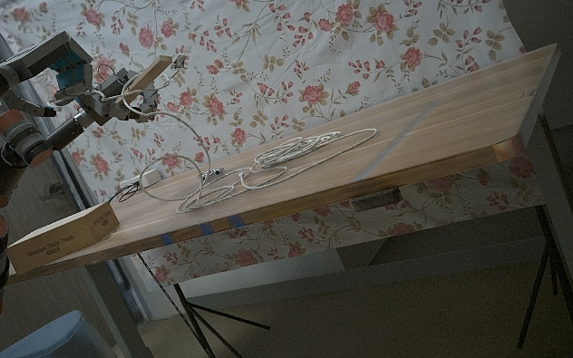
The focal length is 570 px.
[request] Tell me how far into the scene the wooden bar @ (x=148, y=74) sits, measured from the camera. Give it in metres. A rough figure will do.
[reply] 1.2 m.
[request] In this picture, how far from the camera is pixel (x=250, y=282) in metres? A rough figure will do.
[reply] 3.0 m.
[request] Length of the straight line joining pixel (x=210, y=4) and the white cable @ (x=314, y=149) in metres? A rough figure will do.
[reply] 0.7 m.
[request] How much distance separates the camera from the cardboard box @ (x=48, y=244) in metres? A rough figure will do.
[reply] 1.2 m.
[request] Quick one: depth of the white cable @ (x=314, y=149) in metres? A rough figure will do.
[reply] 1.2 m.
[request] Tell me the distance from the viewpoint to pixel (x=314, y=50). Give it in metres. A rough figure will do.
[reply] 1.6 m.
